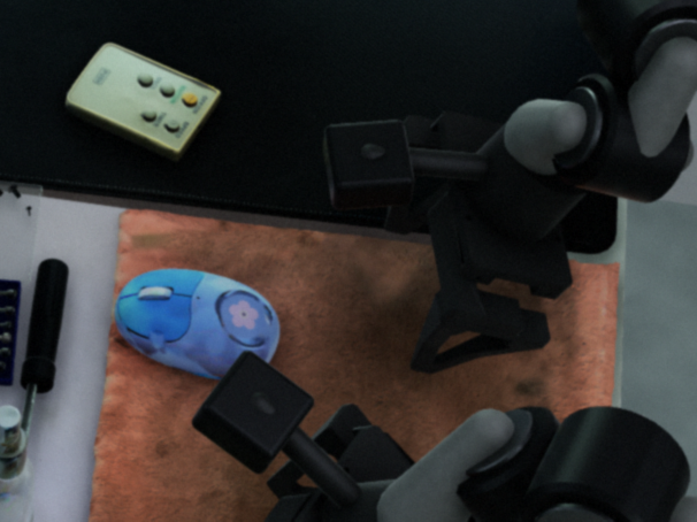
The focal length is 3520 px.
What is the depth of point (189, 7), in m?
2.129
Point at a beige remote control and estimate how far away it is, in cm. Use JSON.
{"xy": [166, 128], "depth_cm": 205.3}
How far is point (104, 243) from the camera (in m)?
2.020
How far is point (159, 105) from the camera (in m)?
2.065
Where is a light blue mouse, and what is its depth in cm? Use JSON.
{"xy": [193, 323], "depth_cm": 195.0}
